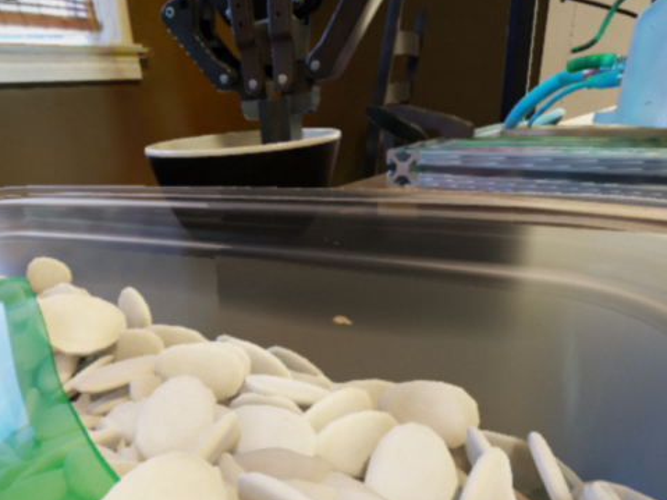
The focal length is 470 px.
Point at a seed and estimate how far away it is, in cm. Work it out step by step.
Location: (272, 458)
Edge pixels: (234, 455), (328, 472)
Apparent span = √((328 − 234)² + (472 − 455)²) = 96 px
Physical span ≈ 1.4 cm
Depth = focal length × physical span ÷ apparent span = 470 × 1.4 ÷ 96 = 6.9 cm
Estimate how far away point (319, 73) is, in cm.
24.7
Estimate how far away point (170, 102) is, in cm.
148.8
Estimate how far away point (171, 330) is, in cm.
10.3
